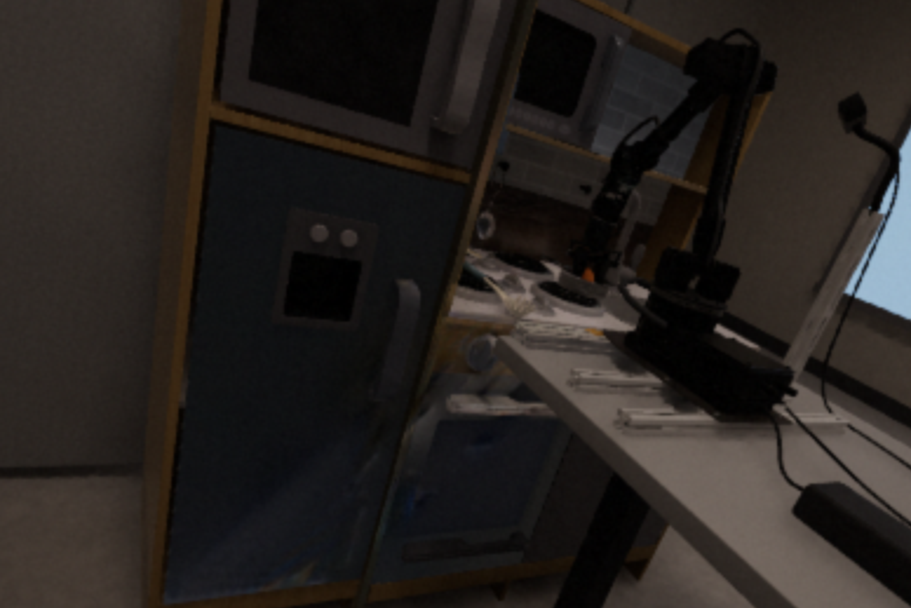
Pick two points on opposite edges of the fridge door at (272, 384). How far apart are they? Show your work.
Actual size ≈ 28.9 cm
Edge pixels: (190, 364), (403, 418)
Size in pixels = √((403 - 190)² + (418 - 364)²) = 220 px
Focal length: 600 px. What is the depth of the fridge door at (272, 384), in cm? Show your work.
Distance = focal length · actual size / size in pixels = 600 · 28.9 / 220 = 78.8 cm
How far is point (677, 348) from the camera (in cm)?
71.3
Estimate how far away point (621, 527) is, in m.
0.597
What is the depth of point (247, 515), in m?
0.839
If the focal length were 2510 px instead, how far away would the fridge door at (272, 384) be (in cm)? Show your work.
Distance = focal length · actual size / size in pixels = 2510 · 28.9 / 220 = 329.7 cm
